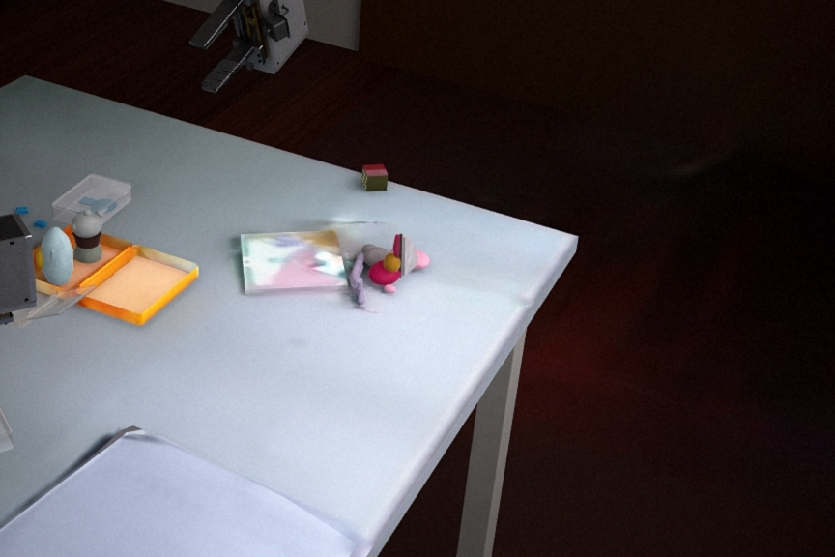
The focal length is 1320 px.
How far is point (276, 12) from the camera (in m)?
1.514
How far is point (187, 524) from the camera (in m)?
1.278
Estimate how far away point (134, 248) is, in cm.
165.3
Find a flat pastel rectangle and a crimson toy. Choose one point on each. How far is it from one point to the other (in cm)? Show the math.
Flat pastel rectangle: at (308, 262), depth ≈ 168.8 cm
Crimson toy: at (398, 261), depth ≈ 165.8 cm
Gap in the image plane ≈ 11.7 cm
Depth gap = 168.8 − 165.8 = 3.0 cm
Straight-line distance = √(gap in the image plane² + depth gap²) = √(11.7² + 3.0²) = 12.1 cm
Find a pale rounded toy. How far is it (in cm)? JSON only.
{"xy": [57, 265], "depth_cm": 156.7}
